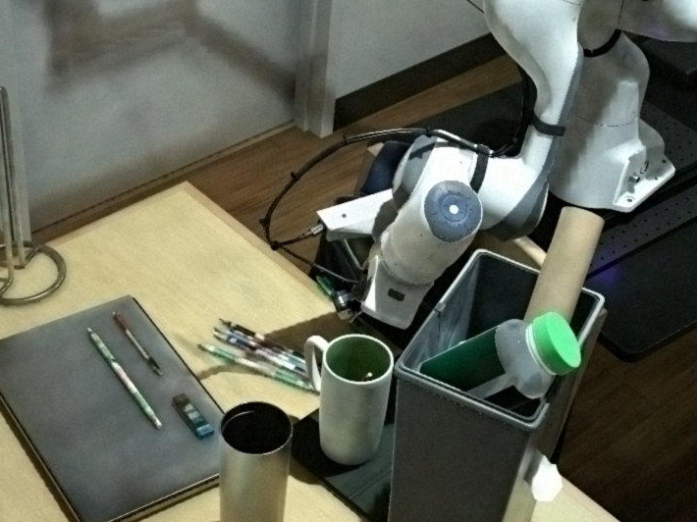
i need the depth for the spot at pixel (201, 339)
A rough figure will do. Reply in plain English.
It's roughly 1.8 m from the lens.
i need the depth for the silver holder @ (60, 261)
A rough figure will do. Reply in plain English.
It's roughly 1.9 m from the lens.
i need the depth for the grey bin @ (454, 440)
A rough figure will do. Reply in plain English.
It's roughly 1.3 m from the lens.
i need the depth for the dark grey laptop @ (125, 454)
A rough figure will do. Reply in plain English.
It's roughly 1.6 m from the lens.
i need the depth for the steel tumbler @ (244, 521)
A rough figure will do. Reply in plain English.
It's roughly 1.5 m from the lens.
i need the depth for the spot at pixel (45, 12)
A rough figure will do. Reply in plain English.
It's roughly 2.8 m from the lens.
